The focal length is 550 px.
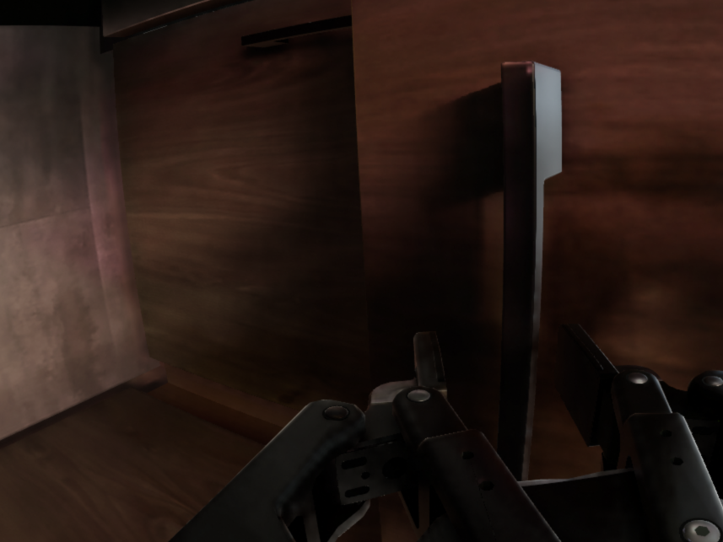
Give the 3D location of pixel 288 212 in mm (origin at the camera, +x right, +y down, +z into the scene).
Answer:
(-76, -60, 569)

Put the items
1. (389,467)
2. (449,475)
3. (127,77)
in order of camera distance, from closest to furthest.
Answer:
(449,475)
(389,467)
(127,77)

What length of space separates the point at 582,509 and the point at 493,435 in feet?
0.446

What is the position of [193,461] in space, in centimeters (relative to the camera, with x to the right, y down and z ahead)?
(-19.5, 22.1, 59.5)

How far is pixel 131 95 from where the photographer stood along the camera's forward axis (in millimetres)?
676

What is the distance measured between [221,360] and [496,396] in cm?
55.1

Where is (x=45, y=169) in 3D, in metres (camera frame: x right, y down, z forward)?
(-0.471, -0.146, 0.718)

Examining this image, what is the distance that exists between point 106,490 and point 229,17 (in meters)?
0.536

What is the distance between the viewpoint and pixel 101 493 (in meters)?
0.529

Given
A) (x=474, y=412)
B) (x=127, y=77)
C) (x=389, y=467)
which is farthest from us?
(x=127, y=77)

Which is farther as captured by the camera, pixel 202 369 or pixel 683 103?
pixel 202 369

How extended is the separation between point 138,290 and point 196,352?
0.139 m

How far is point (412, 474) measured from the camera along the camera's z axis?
4.59 inches

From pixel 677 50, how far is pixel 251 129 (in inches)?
19.17

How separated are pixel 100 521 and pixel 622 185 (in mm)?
555

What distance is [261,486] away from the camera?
0.091 metres

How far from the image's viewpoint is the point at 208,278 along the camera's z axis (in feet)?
2.200

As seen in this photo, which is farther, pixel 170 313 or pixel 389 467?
pixel 170 313

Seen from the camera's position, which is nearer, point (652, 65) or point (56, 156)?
point (652, 65)

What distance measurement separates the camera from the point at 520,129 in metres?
0.143

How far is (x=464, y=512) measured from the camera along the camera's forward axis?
77mm

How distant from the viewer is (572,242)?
17.5 centimetres

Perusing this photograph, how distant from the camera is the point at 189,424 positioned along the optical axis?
0.676 metres
